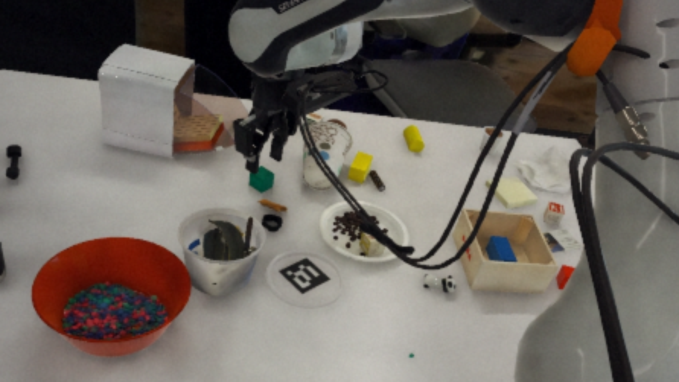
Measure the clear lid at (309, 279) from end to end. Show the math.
True size ≈ 11.6 cm
Opposite edges: (268, 266), (342, 291)
Apparent size = sqrt((342 - 268)^2 + (291 - 266)^2) = 78 px
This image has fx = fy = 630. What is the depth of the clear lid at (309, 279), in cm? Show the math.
Distance = focal length * true size / apparent size = 630 * 11.6 / 78 = 93.7 cm
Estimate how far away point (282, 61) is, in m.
0.76
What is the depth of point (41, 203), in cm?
92.5
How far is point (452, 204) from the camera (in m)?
1.17
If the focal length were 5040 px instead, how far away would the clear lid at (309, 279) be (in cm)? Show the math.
Distance = focal length * true size / apparent size = 5040 * 11.6 / 78 = 749.5 cm
